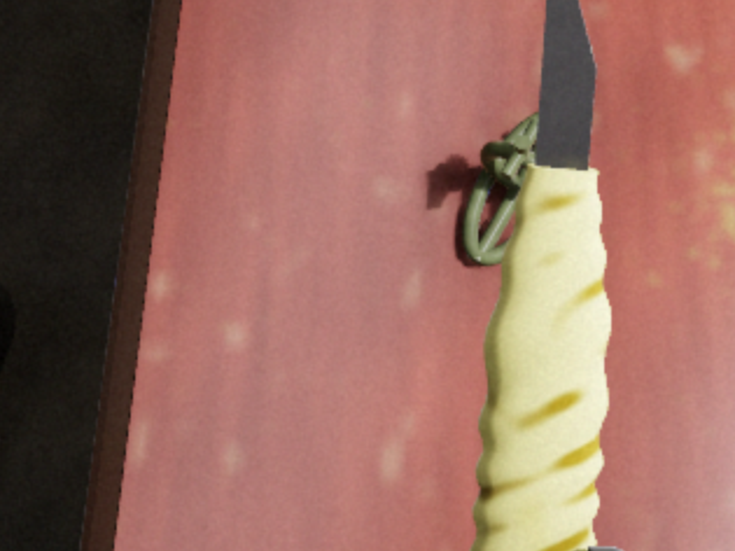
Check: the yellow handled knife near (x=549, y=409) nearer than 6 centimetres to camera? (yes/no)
no
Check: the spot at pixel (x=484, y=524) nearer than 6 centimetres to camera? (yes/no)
no
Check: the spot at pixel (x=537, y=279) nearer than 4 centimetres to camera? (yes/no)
no
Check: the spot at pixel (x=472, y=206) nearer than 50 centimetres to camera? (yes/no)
yes
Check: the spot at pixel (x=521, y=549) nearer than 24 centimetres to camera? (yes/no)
yes
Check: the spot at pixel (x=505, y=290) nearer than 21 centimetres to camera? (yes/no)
yes
